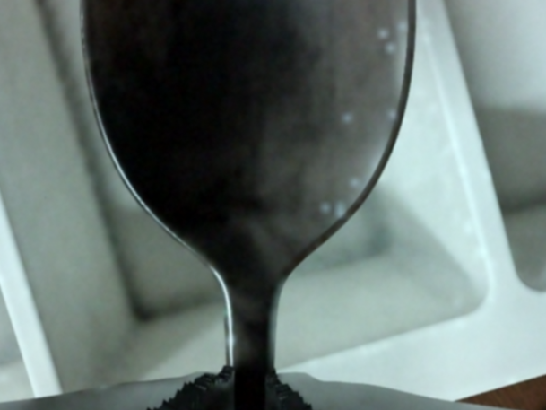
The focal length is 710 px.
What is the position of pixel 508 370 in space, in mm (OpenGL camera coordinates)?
(51, -36, -156)

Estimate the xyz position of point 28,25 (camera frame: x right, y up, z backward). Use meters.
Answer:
(-0.064, 0.047, -0.184)

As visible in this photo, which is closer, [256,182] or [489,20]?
[256,182]

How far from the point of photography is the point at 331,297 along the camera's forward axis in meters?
0.18

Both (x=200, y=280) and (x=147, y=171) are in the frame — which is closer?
(x=147, y=171)

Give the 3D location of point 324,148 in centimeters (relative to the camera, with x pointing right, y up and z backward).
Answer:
(0.7, 0.7, -9.3)

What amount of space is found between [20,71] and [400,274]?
108 mm

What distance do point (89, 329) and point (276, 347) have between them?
1.82 inches

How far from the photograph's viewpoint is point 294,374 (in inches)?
3.46

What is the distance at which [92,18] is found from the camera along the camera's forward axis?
8.4 cm

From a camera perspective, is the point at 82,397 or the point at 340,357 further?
the point at 340,357

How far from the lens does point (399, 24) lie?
0.09 meters

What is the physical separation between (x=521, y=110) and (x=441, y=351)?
0.08 metres

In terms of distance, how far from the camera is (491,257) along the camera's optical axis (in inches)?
6.07

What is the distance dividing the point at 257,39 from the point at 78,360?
0.328ft

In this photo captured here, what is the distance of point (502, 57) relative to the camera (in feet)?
0.66

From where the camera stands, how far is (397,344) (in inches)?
6.08

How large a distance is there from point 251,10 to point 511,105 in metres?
0.13

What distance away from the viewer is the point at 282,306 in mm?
185

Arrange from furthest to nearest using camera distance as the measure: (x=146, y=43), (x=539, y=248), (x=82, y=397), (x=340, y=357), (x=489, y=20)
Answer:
(x=489, y=20) → (x=539, y=248) → (x=340, y=357) → (x=146, y=43) → (x=82, y=397)

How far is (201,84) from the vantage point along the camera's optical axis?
0.09 meters

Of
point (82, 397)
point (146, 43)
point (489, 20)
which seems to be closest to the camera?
point (82, 397)

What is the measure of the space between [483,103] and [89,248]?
115mm
